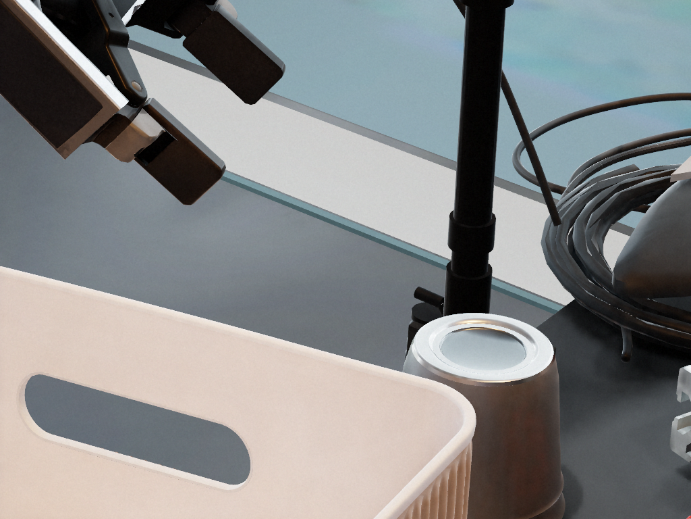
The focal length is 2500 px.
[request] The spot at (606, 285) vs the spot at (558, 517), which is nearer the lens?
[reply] The spot at (558, 517)
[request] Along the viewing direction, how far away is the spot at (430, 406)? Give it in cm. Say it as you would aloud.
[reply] Eighty-three centimetres
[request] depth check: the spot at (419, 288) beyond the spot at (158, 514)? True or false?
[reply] True
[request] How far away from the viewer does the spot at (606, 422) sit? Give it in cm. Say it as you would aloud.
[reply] One hundred nine centimetres
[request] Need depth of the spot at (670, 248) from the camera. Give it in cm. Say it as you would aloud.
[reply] One hundred thirteen centimetres
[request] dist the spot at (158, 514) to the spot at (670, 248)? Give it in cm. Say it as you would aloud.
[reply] Thirty-three centimetres
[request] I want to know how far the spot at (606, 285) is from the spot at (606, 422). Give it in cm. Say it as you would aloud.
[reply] Ten centimetres
